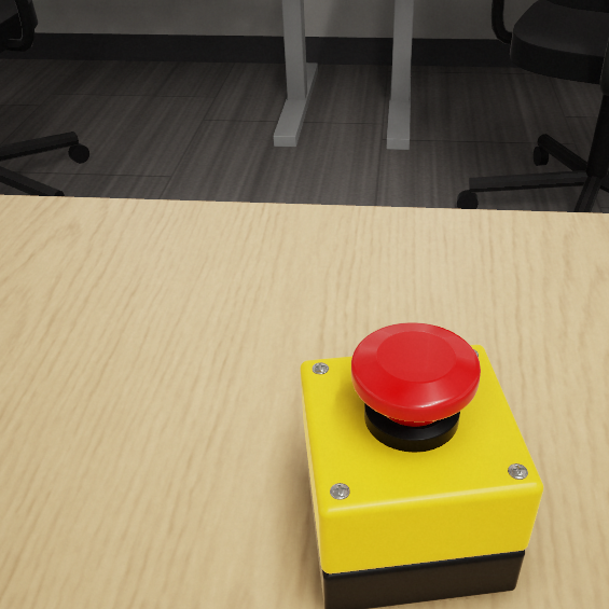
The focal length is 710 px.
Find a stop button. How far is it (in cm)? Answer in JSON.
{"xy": [427, 443], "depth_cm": 21.8}
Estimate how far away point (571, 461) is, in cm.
29.2
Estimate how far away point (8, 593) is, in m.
0.25
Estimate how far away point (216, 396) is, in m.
0.32
